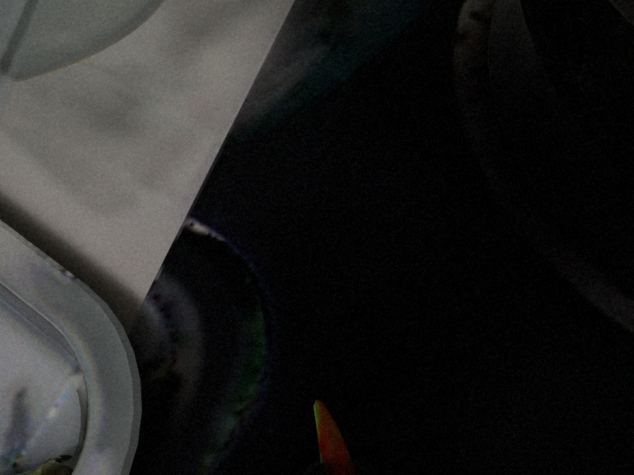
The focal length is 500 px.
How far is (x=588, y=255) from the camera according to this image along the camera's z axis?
149 millimetres

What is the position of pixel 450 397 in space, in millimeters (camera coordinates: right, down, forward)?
(36, 43, 135)

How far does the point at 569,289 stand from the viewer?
147 mm

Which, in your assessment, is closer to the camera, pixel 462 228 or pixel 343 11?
pixel 462 228

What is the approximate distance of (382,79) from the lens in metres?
0.173

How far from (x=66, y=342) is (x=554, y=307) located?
13.1 centimetres

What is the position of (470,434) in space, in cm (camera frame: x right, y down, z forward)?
(4.1, 5.2, 13.2)

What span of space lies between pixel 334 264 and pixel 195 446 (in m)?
0.062

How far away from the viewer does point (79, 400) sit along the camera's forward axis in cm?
13.1

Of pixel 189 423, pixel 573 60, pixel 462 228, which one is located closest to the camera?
pixel 189 423

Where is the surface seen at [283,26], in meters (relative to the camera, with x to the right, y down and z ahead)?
(-0.012, -0.076, 0.181)

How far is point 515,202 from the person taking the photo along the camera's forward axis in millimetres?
154

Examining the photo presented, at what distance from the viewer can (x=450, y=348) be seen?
140 mm

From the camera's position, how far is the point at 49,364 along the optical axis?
134mm

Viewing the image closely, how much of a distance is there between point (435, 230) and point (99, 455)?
106 millimetres

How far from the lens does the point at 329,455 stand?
0.107m

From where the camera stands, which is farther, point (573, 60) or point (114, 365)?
point (573, 60)

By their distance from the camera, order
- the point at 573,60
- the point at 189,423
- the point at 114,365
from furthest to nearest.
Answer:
1. the point at 573,60
2. the point at 189,423
3. the point at 114,365

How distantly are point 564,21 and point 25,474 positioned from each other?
217mm

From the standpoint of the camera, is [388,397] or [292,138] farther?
[292,138]

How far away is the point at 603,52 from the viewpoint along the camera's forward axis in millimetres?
179

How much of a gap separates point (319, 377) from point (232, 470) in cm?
3.2
